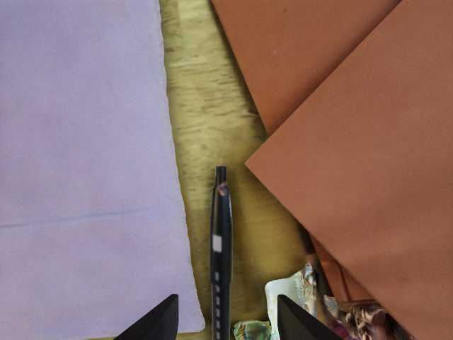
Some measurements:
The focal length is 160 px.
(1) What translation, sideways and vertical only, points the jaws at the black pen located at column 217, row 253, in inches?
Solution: Go 0.2 in to the left and 0.6 in up.
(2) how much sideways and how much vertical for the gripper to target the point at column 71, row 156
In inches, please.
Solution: Translate 3.3 in to the left and 2.6 in up.
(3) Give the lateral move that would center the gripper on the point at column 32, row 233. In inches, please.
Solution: Just about 4.3 in to the left.
